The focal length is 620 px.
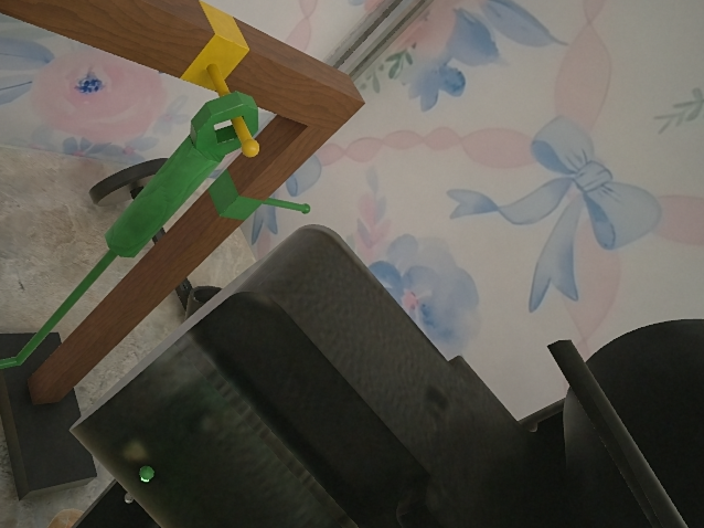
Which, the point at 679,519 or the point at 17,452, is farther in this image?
the point at 17,452

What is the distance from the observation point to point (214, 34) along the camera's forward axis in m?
0.229

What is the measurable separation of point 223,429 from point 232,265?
2.061 ft

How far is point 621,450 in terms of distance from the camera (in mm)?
81

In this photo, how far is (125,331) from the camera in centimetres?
40.7

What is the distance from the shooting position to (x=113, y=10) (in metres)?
0.201

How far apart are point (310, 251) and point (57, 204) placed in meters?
0.541

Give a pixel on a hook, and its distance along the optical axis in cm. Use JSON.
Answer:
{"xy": [191, 175], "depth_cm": 24.0}

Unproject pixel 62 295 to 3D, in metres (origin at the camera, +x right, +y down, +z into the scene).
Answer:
(-0.254, 0.028, 0.537)

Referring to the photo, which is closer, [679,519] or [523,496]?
[679,519]

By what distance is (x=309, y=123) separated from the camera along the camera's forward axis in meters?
0.302

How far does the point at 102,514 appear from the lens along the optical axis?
0.216 metres

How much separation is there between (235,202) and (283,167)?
0.033 meters

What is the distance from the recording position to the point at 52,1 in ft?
0.620

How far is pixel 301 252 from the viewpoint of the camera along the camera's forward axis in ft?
0.427

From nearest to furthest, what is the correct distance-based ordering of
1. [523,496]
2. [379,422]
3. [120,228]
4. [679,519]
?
[679,519] → [379,422] → [523,496] → [120,228]

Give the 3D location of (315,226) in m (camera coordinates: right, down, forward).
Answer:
(-0.009, -0.009, 0.143)

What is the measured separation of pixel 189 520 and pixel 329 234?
0.218 ft
